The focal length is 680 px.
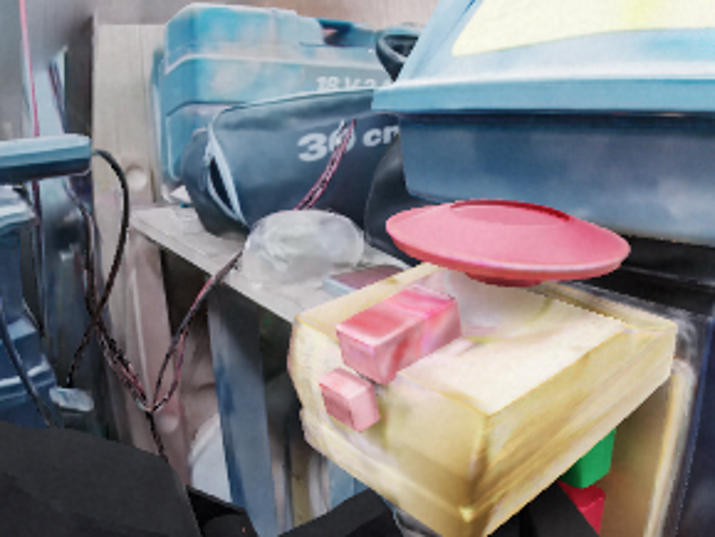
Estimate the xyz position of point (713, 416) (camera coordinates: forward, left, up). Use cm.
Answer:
(13.3, -7.7, -3.4)

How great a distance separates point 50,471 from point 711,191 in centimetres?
20.9

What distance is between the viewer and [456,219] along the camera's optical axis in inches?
4.19

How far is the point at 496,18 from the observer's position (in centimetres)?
15.9

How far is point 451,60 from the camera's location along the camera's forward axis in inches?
6.64

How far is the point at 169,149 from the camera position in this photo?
2.721ft

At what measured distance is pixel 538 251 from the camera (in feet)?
0.317

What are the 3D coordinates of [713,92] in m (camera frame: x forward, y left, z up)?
(0.098, -0.058, 0.029)

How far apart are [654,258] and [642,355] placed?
38 millimetres

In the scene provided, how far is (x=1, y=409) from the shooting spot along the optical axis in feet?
1.803

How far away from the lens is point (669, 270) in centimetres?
13.4

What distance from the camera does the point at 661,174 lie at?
0.380 feet

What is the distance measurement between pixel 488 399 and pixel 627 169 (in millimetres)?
60

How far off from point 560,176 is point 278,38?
2.460 feet

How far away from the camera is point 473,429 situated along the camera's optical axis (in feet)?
0.282

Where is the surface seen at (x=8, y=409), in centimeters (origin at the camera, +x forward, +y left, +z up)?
(55.4, 31.6, -12.7)

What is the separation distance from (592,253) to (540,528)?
4.3 cm
